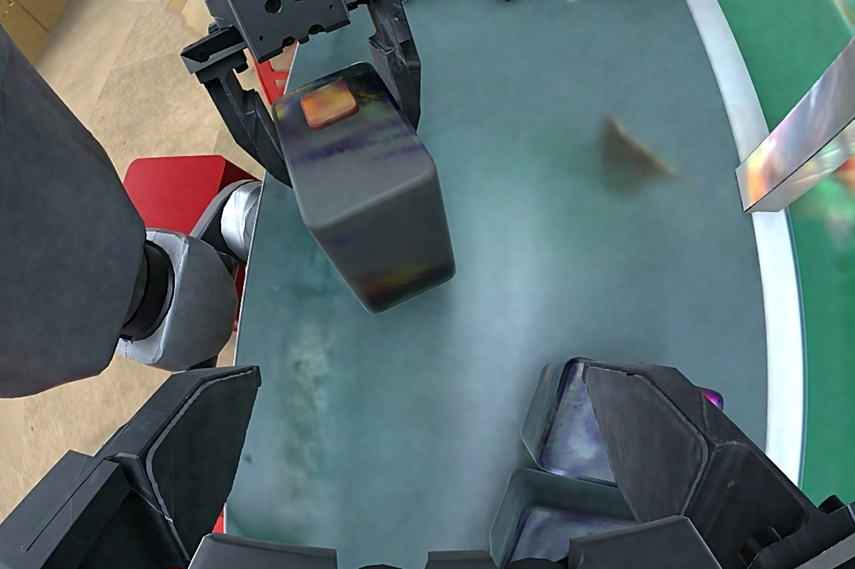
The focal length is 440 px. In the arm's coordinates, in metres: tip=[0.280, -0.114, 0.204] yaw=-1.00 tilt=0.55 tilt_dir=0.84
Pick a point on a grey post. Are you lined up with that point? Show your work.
Grey post: at (842, 108)
Where the gripper would land: (460, 376)
Gap right in the picture: about 0.231 m
Gap up in the picture: about 0.114 m
Picture right, in the arm's axes = (cos(yaw), sin(yaw)) = (cos(-1.00), sin(-1.00)) = (0.540, -0.841)
Picture up, in the arm's axes = (-sin(yaw), cos(yaw)) = (0.841, 0.540)
Move = gap right * picture right + gap up * picture up = 0.231 * (0.540, -0.841) + 0.114 * (0.841, 0.540) = (0.221, -0.133) m
Goal = tip + move = (0.280, -0.114) + (0.221, -0.133) = (0.501, -0.247) m
Distance to move = sqrt(0.221^2 + (-0.133)^2) = 0.258 m
Lined up (within 0.02 m)? 0.258 >= 0.02, so no
